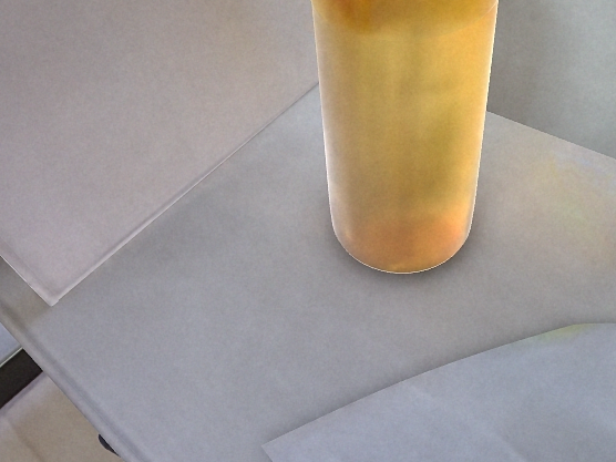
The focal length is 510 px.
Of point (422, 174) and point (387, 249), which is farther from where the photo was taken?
point (387, 249)

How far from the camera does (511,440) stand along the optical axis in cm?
21.7

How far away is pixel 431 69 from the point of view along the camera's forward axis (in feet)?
0.573

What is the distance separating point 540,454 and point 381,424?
0.067 metres

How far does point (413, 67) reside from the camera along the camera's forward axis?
0.570 ft

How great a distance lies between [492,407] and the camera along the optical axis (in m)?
0.226

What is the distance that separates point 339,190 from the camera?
24.8cm

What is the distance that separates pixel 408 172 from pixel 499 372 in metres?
0.103

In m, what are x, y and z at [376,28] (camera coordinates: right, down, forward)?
(0.023, -0.068, 0.165)

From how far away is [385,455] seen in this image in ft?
0.727

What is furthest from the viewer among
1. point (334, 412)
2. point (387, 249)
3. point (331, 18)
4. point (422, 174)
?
point (387, 249)

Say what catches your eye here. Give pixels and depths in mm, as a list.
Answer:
- orange plastic bottle (418,165): 210 mm

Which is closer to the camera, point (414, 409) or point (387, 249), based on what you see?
point (414, 409)

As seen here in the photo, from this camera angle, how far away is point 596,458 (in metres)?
0.208

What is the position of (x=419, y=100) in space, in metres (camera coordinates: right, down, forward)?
(0.042, -0.049, 0.185)

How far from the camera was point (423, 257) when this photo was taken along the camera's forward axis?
261mm

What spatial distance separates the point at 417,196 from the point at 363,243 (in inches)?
1.88
